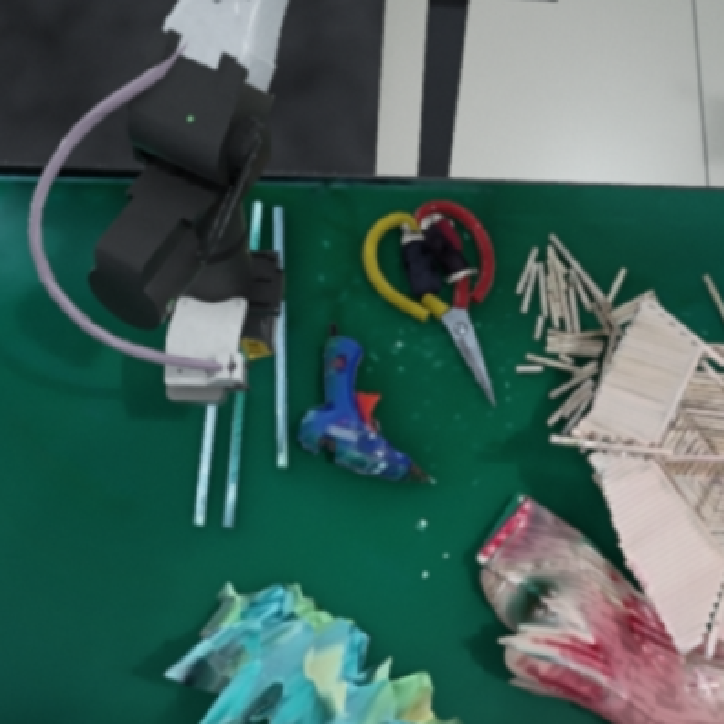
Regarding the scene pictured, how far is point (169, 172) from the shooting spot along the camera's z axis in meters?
0.705

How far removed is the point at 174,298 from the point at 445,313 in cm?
29.6

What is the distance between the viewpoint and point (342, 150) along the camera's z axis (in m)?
1.871

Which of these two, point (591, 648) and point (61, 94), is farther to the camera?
point (61, 94)

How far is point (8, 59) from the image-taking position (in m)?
1.956

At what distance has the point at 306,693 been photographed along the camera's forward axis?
74.5 cm

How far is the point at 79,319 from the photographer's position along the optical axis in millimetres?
684

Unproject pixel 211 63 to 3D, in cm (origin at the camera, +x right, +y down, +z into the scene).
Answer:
(-9.2, -18.0, 65.3)

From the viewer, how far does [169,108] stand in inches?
26.03

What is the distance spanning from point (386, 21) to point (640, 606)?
1429mm

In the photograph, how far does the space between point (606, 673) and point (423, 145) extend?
769 mm

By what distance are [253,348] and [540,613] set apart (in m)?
0.308

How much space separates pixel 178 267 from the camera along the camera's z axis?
0.697 metres

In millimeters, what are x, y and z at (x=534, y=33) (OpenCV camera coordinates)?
(310, -589, 1960)

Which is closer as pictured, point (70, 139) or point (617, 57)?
point (70, 139)

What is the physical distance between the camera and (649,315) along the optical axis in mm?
808

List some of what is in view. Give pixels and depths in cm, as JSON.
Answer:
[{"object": "wooden stick model", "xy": [681, 556], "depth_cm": 73.5}, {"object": "crumpled turquoise sculpture", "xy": [304, 681], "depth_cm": 75.2}, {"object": "blue hot glue gun", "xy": [346, 436], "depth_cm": 86.1}]

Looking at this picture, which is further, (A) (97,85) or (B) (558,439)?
(A) (97,85)
